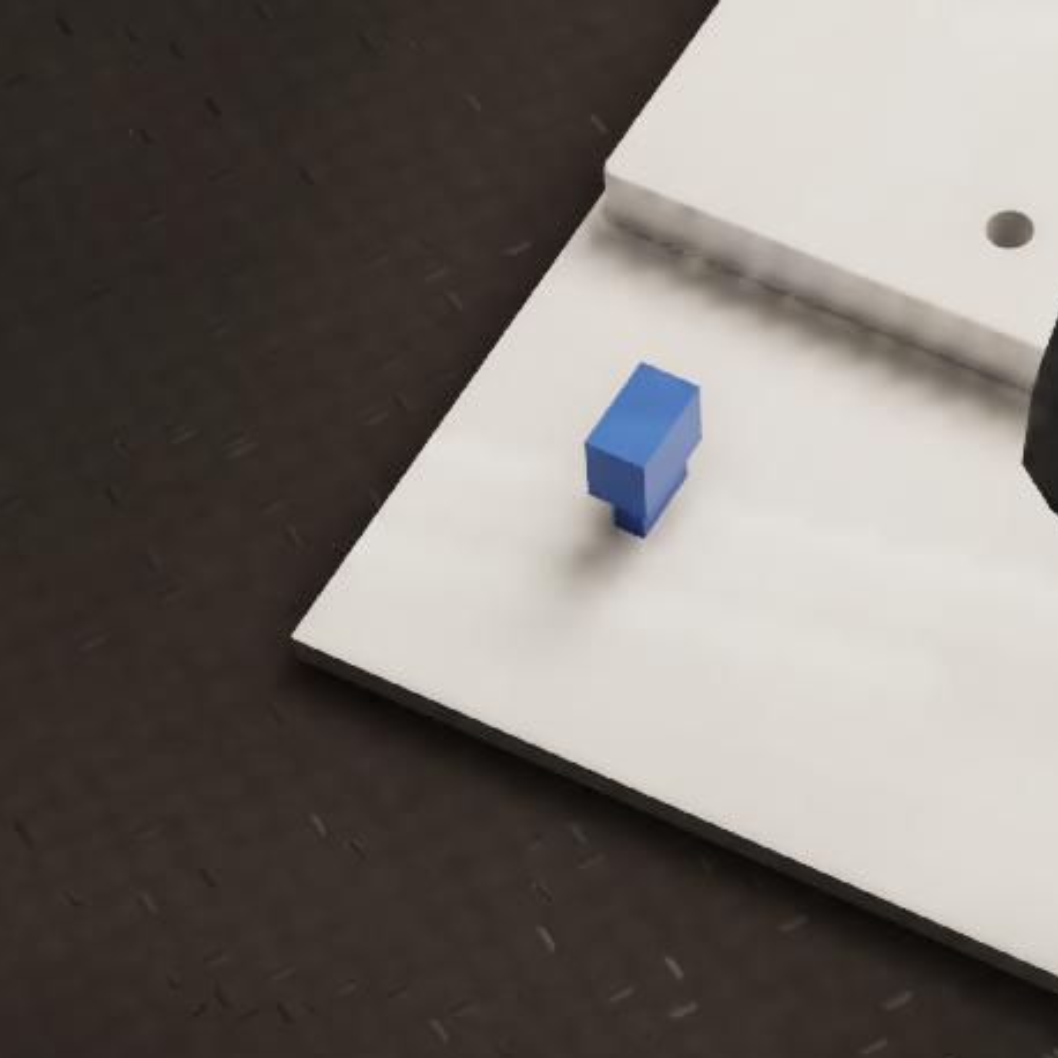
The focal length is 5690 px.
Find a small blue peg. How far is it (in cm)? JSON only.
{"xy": [641, 446], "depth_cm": 101.9}
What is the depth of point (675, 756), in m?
1.012
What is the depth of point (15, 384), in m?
1.071
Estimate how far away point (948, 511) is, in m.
1.041
